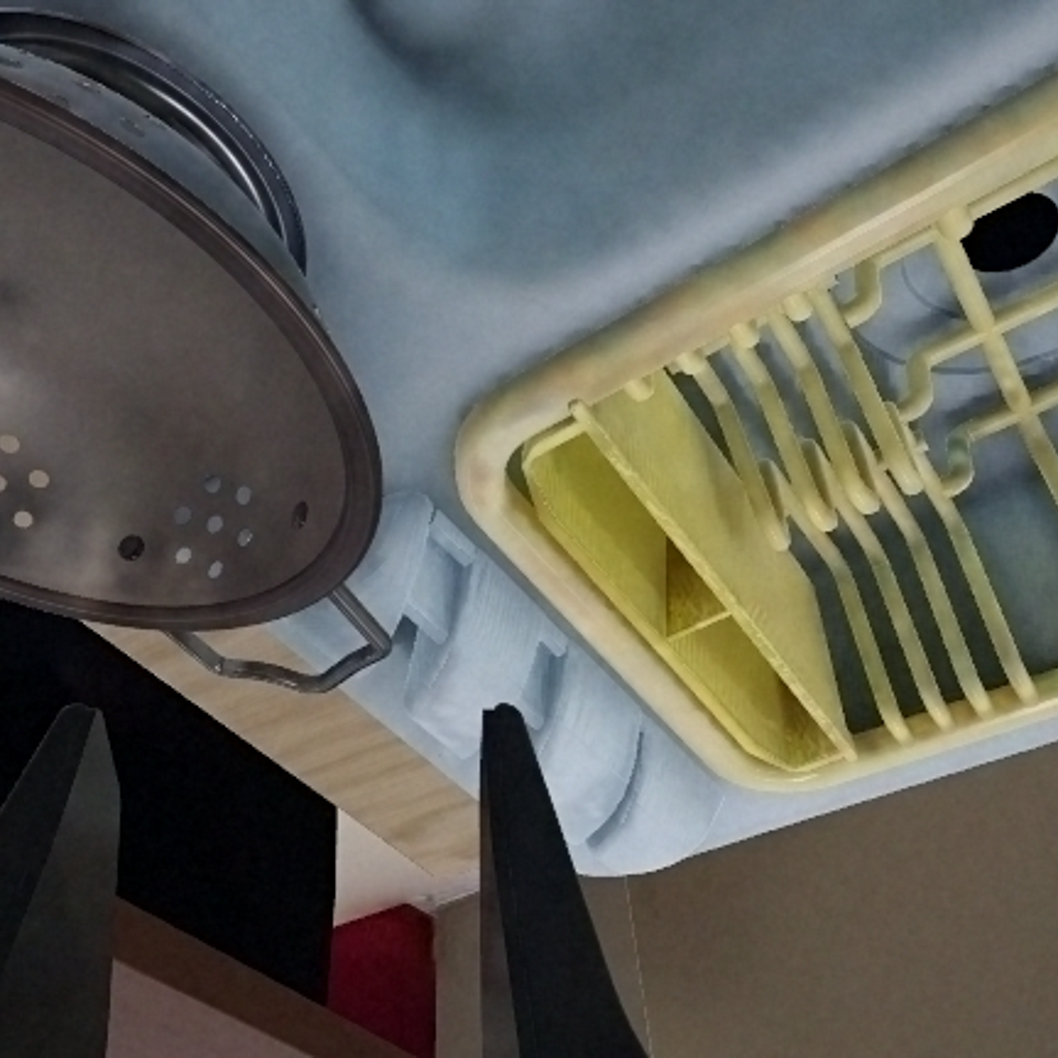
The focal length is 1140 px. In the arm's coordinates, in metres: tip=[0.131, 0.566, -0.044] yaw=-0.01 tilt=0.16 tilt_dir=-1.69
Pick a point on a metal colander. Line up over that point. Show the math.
Metal colander: at (96, 165)
Going straight down, the gripper lands at: (334, 424)
Offset right in the image ≈ -0.019 m
Offset up in the image ≈ 0.032 m
Image right, in the arm's axes = (cos(yaw), sin(yaw)) = (cos(-0.01), sin(-0.01)) = (1.000, -0.010)
Image up, in the arm's axes = (-sin(yaw), cos(yaw)) = (0.010, 1.000)
Move = offset right × image right + offset up × image up = -0.019 × (1.000, -0.010) + 0.032 × (0.010, 1.000) = (-0.019, 0.032) m
Target = tip + move = (0.131, 0.566) + (-0.019, 0.032) = (0.112, 0.598) m
Distance to move = √((-0.019)² + 0.032²) = 0.037 m
Lined up already (within 0.02 m)? 0.037 ≥ 0.02, so no
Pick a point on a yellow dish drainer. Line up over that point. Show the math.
Yellow dish drainer: at (760, 713)
Going straight down, the gripper lands at: (334, 424)
Offset right in the image ≈ 0.081 m
Offset up in the image ≈ -0.118 m
Image right, in the arm's axes = (cos(yaw), sin(yaw)) = (cos(-0.01), sin(-0.01)) = (1.000, -0.010)
Image up, in the arm's axes = (-sin(yaw), cos(yaw)) = (0.010, 1.000)
Move = offset right × image right + offset up × image up = 0.081 × (1.000, -0.010) + (-0.118) × (0.010, 1.000) = (0.080, -0.119) m
Target = tip + move = (0.131, 0.566) + (0.080, -0.119) = (0.211, 0.447) m
Distance to move = √(0.080² + (-0.119)²) = 0.143 m
Lined up already (within 0.02 m)? 0.143 ≥ 0.02, so no
